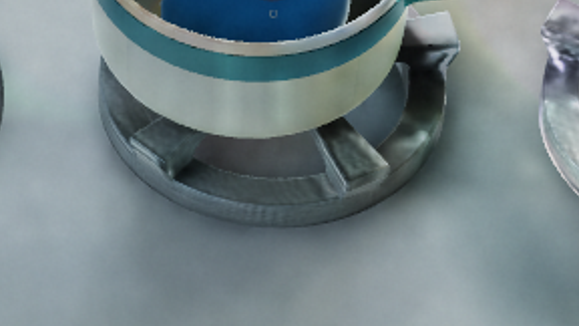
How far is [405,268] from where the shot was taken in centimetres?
151.0

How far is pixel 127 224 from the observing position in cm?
151.7

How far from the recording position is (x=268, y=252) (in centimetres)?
151.2

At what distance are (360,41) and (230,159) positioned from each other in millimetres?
89

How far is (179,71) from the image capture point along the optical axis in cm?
148.2

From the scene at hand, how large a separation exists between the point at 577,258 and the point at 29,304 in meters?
0.205

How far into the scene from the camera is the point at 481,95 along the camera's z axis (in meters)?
1.568

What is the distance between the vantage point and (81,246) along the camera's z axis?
1.509 m

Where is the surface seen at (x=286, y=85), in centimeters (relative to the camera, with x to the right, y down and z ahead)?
(-0.1, -2.8, 148.1)

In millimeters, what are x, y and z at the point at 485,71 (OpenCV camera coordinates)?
(76, -35, 1577)

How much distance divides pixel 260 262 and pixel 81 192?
0.074 m

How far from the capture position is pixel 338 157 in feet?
4.952

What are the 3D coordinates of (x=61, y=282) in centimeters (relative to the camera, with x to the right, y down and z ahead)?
(-8.4, 4.4, 149.8)

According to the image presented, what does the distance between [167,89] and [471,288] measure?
0.134m

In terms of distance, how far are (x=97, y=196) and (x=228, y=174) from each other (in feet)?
0.164

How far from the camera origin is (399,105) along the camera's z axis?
1.563 metres

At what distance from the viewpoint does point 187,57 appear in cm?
147.2
